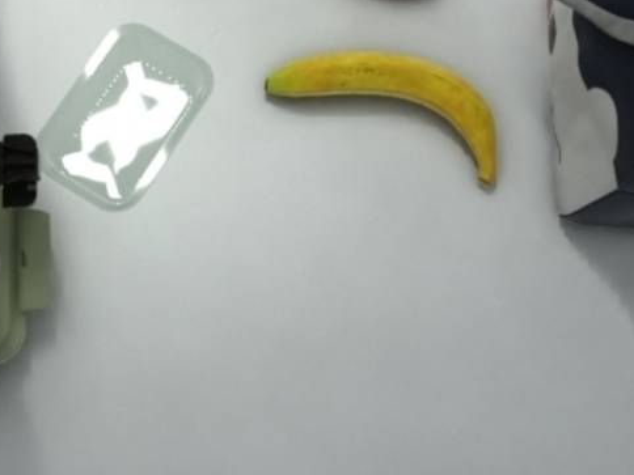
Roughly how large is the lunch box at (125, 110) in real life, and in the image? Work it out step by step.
Actual size ≈ 15.0 cm
Opposite edges: (72, 192), (172, 41)
Size in pixels = √((172 - 72)² + (192 - 41)²) = 181 px
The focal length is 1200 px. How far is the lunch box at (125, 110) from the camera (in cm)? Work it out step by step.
Depth = focal length · actual size / size in pixels = 1200 · 15.0 / 181 = 99.4 cm
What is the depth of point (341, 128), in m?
1.001
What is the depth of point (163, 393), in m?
0.927
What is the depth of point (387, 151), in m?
0.993
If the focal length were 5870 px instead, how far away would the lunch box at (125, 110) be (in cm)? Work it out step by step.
Depth = focal length · actual size / size in pixels = 5870 · 15.0 / 181 = 486.5 cm
